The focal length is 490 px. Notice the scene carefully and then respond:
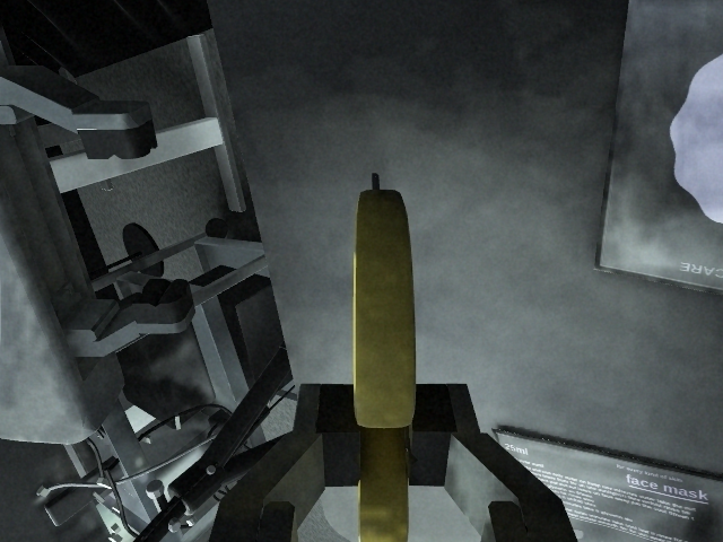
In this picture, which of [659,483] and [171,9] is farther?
[171,9]

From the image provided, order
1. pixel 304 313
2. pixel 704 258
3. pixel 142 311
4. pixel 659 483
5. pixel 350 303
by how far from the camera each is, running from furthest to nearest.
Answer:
pixel 304 313
pixel 350 303
pixel 659 483
pixel 704 258
pixel 142 311

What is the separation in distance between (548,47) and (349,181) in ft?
0.503

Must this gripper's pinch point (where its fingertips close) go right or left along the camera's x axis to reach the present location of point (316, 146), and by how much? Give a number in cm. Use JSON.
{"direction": "left", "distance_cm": 3.7}

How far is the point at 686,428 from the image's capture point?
274 millimetres

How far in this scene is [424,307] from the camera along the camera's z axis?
0.354 m

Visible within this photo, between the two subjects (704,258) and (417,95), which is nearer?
(704,258)

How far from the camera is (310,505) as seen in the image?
0.354 ft

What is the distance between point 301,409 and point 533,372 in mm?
247

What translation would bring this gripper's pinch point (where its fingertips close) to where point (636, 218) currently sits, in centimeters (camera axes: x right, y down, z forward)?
(12.7, -5.8, 11.3)

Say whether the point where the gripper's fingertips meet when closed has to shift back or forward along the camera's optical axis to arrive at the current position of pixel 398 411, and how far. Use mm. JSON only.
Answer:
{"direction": "back", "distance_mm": 35}

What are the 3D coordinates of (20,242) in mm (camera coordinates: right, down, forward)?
(-117, -10, 169)

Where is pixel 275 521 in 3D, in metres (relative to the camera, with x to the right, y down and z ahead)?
(-0.015, 0.043, 0.085)

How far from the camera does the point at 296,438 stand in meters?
0.103

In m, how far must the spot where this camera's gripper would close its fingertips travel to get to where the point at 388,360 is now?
0.041

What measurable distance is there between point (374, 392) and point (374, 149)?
0.831 ft

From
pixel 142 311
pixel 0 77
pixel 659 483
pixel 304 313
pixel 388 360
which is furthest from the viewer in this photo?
pixel 304 313

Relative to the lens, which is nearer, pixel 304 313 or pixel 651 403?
pixel 651 403

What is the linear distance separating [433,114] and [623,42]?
0.101 metres

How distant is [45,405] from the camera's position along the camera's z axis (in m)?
0.204

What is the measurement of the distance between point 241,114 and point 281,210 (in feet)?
0.262

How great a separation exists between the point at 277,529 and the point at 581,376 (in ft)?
0.863

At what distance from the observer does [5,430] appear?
213 mm

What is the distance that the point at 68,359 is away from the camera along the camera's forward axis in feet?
0.641

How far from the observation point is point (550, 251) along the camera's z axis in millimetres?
278

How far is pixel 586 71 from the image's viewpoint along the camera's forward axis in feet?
0.753

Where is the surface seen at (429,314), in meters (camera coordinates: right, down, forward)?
(0.049, 0.031, 0.353)
